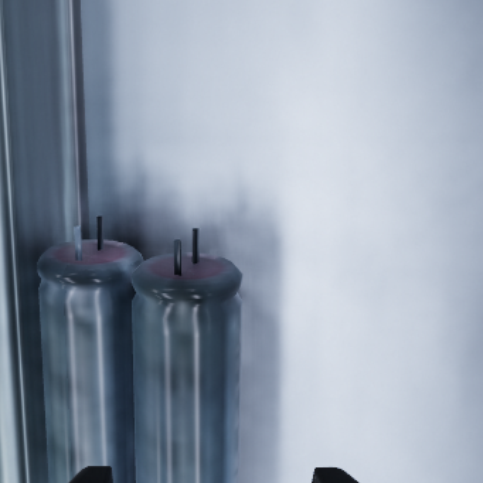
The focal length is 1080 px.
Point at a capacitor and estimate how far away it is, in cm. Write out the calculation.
Pixel: (167, 346)
Opposite edges: (134, 404), (240, 404)
Apparent size = 240 - 134 = 106 px
True size: about 1.3 cm
Distance from the camera = focal length * true size / apparent size = 1080 * 1.3 / 106 = 13.2 cm
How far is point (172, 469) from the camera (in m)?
0.134
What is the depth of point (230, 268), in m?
0.131
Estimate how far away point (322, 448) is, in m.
0.142
